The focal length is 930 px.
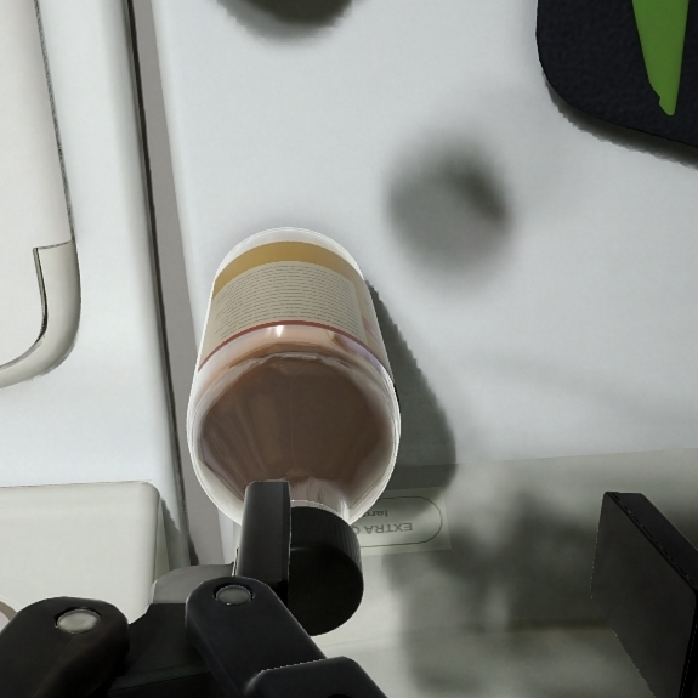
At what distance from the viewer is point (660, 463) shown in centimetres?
43.1

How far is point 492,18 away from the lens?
0.347 meters

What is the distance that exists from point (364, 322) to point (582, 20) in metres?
0.135

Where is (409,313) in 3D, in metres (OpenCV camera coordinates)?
(0.026, -0.015, 0.396)

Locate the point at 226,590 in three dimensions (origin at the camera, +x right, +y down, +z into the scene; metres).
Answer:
(-0.015, 0.030, 0.116)

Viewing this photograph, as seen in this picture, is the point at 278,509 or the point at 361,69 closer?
the point at 278,509

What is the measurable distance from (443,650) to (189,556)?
0.139 metres

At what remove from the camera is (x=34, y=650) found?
10.3cm

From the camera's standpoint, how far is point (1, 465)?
40.7 cm

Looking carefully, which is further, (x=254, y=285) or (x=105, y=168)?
(x=105, y=168)

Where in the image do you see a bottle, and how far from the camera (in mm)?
(255, 396), 257 mm

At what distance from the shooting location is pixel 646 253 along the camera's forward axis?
392 mm

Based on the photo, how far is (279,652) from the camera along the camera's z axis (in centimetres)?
10.4

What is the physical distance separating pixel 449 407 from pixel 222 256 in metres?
0.121

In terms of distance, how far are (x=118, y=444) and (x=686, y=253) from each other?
0.839ft

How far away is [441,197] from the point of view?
375mm

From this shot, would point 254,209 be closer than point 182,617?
No

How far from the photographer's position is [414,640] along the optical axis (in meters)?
0.377
